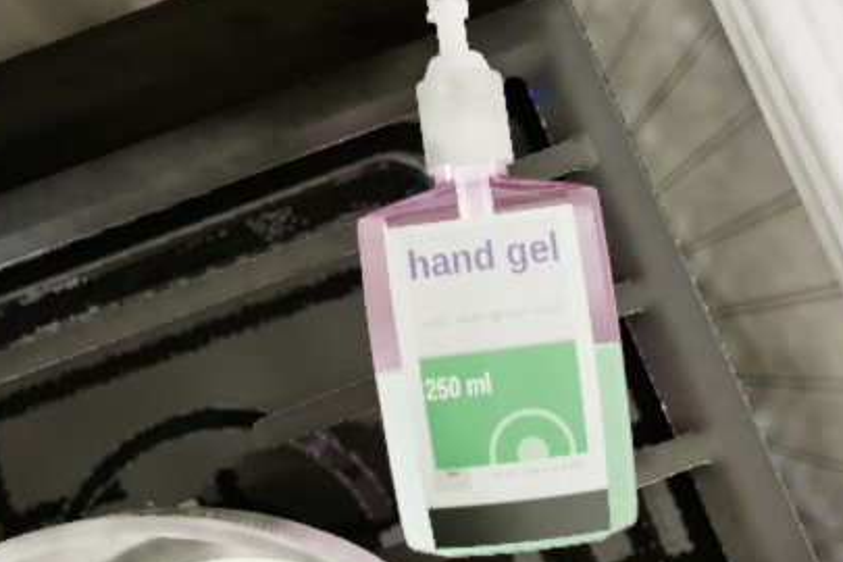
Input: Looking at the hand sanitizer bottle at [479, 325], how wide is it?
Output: 7.1 centimetres
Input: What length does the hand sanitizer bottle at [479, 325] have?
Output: 10.9 centimetres
